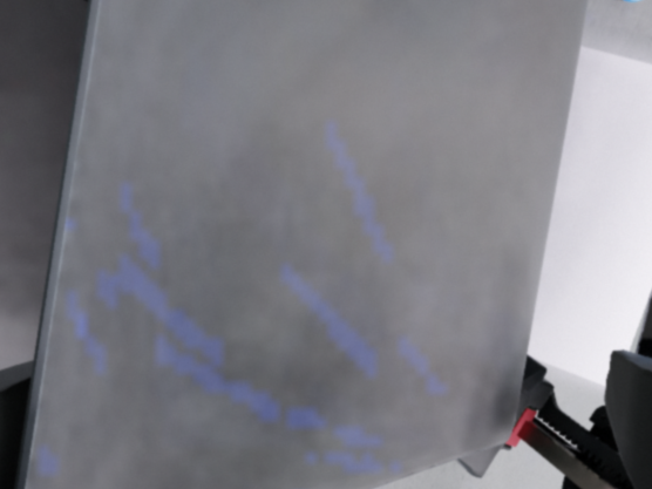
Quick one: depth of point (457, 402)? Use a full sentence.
Measured from the camera, point (457, 402) is 30.7 cm away.
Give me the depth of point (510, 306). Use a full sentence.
Relative to the camera, point (510, 306) sits at a depth of 35.4 cm.
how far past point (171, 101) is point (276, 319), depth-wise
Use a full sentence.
How much farther point (276, 319) is than point (171, 101) from the camera: 3.9 cm.
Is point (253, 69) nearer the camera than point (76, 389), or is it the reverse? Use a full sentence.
Looking at point (253, 69) and point (76, 389), the camera sits closer to point (76, 389).
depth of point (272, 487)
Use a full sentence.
Point (272, 487) has a depth from the camera of 18.8 cm.
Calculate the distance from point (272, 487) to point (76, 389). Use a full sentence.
The straight-line distance between point (272, 487) and point (76, 389) is 7.1 cm.
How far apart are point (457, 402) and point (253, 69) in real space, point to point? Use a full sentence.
The estimated distance from point (253, 69) to point (457, 402) is 17.6 cm.
